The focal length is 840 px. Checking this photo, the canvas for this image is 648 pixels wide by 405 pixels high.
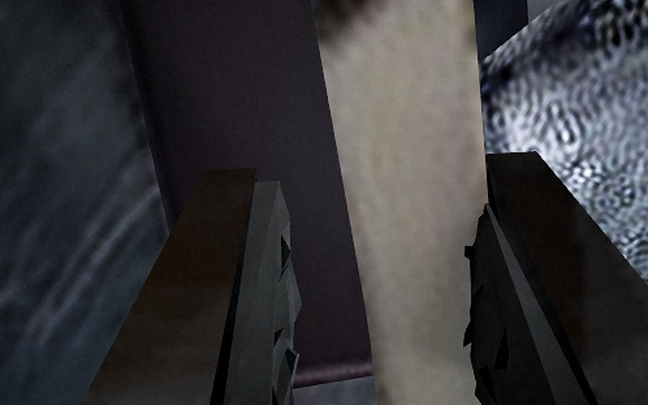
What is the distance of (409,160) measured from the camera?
61mm

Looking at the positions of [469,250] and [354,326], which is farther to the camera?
[354,326]

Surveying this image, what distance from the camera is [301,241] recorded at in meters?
0.167

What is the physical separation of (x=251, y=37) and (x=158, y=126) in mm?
24

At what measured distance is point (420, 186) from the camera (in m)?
0.062

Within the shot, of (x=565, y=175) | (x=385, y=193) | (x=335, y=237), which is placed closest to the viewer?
(x=385, y=193)

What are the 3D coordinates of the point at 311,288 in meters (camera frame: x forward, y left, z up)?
(0.172, 0.003, -0.017)

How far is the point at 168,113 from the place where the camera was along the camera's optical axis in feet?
0.509

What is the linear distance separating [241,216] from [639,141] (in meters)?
0.097

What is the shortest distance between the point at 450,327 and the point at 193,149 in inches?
3.92

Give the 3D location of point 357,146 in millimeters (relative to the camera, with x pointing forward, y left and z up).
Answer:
(60, -2, 4)

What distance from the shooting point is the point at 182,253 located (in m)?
0.057

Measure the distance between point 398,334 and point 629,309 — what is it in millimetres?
23

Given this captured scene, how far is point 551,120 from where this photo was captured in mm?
140

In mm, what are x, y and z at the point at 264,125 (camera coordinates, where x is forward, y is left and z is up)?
(157, 11, 14)

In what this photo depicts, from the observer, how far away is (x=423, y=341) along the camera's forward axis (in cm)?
6.7

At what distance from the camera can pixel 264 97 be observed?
0.155m

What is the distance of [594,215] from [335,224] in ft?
0.161

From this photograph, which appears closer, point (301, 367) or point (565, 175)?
point (565, 175)

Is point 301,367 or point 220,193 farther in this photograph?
point 301,367

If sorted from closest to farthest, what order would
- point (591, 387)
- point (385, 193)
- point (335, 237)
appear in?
point (591, 387) → point (385, 193) → point (335, 237)

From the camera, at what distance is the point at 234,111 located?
15.6 centimetres

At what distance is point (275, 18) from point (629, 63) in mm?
61
